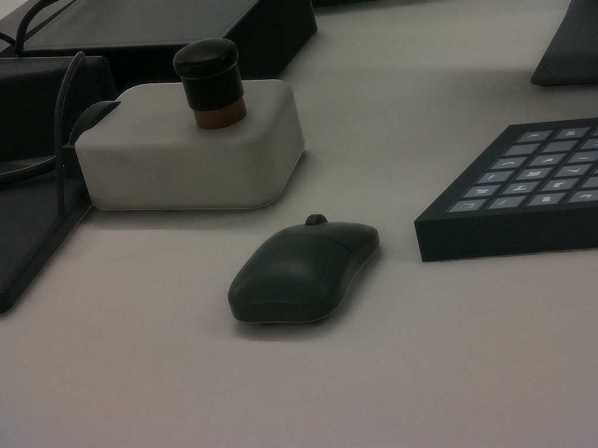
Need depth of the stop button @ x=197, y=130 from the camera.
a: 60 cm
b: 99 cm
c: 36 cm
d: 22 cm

b

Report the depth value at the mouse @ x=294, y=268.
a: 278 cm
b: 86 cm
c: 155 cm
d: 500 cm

b

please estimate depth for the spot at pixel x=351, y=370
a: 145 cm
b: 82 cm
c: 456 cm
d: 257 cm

b

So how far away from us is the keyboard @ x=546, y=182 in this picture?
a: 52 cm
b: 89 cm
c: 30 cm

b

